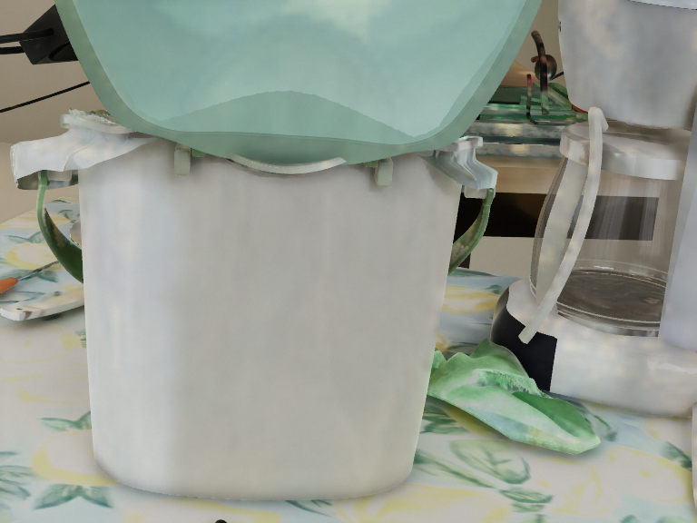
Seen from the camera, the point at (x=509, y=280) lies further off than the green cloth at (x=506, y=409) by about 0.327 meters.
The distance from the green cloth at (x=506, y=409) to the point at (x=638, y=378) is 0.114 meters.
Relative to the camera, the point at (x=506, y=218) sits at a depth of 1.372 meters.
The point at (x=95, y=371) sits 0.732 meters from the camera.
